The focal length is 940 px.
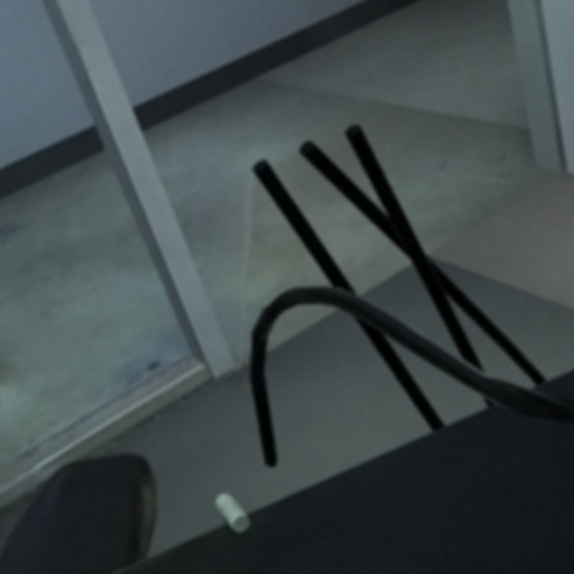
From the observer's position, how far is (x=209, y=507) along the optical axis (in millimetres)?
1563

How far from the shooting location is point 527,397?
0.150 meters

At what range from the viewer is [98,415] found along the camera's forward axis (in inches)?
72.51

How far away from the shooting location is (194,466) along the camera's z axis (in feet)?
5.491

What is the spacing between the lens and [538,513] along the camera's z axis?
0.258 meters

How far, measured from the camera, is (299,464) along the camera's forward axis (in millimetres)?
1592
